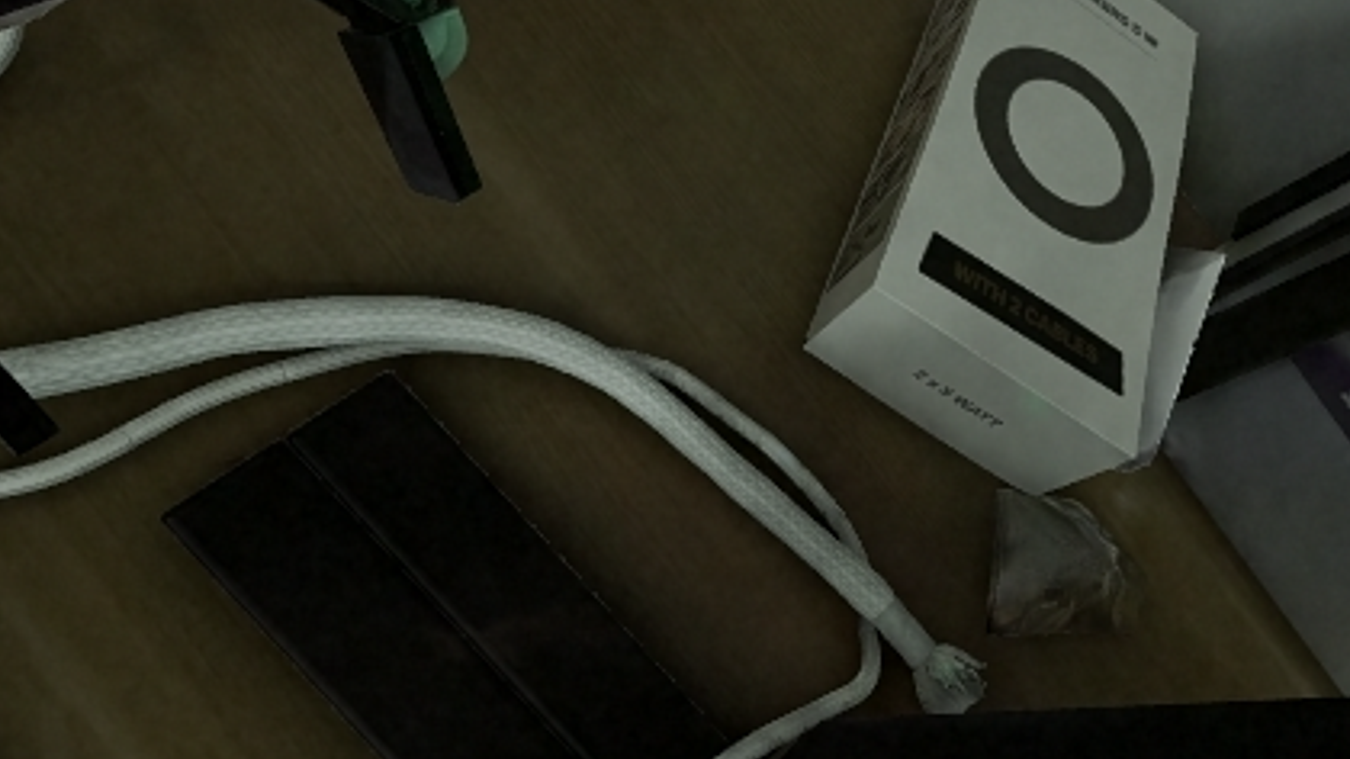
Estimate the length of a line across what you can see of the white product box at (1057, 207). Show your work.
True size ~ 14.0 cm
Opposite edges: (884, 140), (1221, 271)
Size in pixels = sqrt((1221 - 884)**2 + (271 - 140)**2) = 362 px
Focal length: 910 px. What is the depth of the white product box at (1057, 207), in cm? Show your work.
Distance = focal length * true size / size in pixels = 910 * 14.0 / 362 = 35.2 cm
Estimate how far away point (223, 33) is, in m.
0.283
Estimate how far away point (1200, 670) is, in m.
0.369
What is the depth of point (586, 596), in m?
0.256
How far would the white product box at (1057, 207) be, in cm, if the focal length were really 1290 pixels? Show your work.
Distance = focal length * true size / size in pixels = 1290 * 14.0 / 362 = 49.9 cm
